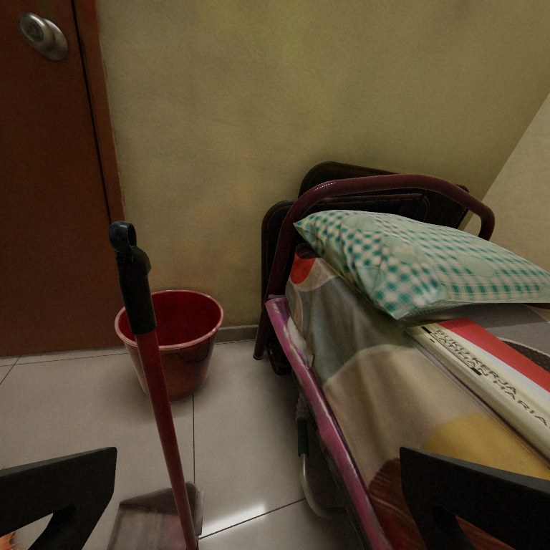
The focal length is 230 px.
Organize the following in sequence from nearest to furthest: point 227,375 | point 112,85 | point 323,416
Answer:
point 323,416 → point 112,85 → point 227,375

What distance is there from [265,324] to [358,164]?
27.21 inches

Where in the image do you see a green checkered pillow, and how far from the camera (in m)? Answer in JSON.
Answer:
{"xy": [443, 261], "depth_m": 0.482}

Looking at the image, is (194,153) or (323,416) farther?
(194,153)

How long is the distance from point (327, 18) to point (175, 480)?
1.034 meters

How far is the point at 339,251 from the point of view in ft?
1.733

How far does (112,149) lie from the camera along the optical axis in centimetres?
60.6

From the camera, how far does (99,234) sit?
0.712 metres

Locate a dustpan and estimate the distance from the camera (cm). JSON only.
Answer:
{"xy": [160, 508], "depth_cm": 58.3}

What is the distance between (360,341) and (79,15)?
0.877 meters

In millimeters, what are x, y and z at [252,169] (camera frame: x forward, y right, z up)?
(736, -72, 337)

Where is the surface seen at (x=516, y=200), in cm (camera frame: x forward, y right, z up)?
(100.6, 105.3, 32.3)

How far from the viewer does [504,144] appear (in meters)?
0.983

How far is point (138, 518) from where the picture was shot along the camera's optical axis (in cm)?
56.4

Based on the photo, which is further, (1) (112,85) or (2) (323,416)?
(1) (112,85)

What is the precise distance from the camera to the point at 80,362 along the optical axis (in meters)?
0.878

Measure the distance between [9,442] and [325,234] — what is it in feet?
3.421

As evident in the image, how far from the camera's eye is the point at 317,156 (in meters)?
0.776

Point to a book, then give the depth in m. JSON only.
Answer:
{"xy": [526, 415], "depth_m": 0.302}

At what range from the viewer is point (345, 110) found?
72.6 cm
